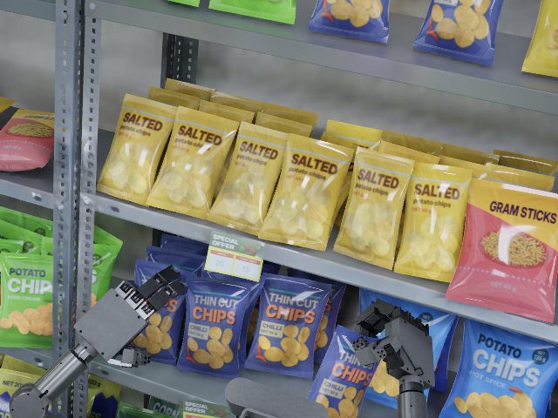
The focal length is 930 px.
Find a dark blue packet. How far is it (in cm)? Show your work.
Location: (285, 331)
Opposite edges: (279, 373), (297, 277)
Apparent size = sqrt((297 - 279)^2 + (373 - 277)^2) = 98 px
Physical size ≈ 20.6 cm
Depth = focal length * physical size / apparent size = 930 * 20.6 / 98 = 195.5 cm
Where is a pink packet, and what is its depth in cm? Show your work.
Location: (522, 241)
Opposite edges: (498, 310), (526, 188)
Apparent size = sqrt((526 - 498)^2 + (310 - 188)^2) = 125 px
Physical size ≈ 21.3 cm
Depth = focal length * physical size / apparent size = 930 * 21.3 / 125 = 158.5 cm
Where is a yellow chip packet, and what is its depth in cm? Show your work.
Location: (305, 158)
Opposite edges: (291, 244), (321, 141)
Apparent size = sqrt((321 - 291)^2 + (244 - 141)^2) = 107 px
Physical size ≈ 19.6 cm
Depth = focal length * physical size / apparent size = 930 * 19.6 / 107 = 170.4 cm
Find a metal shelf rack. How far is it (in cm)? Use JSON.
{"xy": [85, 171], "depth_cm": 178.5}
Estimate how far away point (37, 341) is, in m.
1.996
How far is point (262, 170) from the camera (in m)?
1.695
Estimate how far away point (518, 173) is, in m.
1.620
